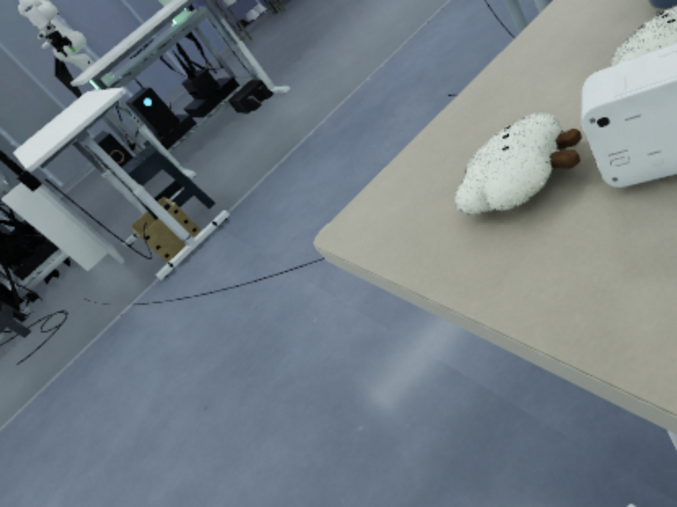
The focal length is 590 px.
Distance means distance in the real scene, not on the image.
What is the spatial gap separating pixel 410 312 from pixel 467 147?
54.86 inches

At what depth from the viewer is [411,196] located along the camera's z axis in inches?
23.31

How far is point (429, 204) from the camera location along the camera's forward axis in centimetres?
56.1

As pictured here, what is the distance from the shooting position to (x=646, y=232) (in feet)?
1.227

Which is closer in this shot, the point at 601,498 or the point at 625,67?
the point at 625,67

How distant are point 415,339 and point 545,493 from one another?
702 millimetres

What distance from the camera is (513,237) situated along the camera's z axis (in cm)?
45.3

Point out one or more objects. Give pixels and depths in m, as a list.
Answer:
- white digital clock (625, 116): 0.375 m

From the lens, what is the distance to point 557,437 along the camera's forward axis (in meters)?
1.295

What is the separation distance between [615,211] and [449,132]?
0.270 metres

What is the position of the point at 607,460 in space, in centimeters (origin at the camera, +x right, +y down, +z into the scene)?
(58.3, 44.7, 118.4)

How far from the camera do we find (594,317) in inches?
13.77

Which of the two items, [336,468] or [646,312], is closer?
[646,312]

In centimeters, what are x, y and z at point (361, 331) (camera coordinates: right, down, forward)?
(8.6, 27.5, 203.5)

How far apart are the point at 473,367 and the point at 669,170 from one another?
1.283 metres

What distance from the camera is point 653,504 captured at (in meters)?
1.066

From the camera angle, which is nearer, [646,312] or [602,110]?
[646,312]

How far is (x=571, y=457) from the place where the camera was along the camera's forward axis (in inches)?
48.79
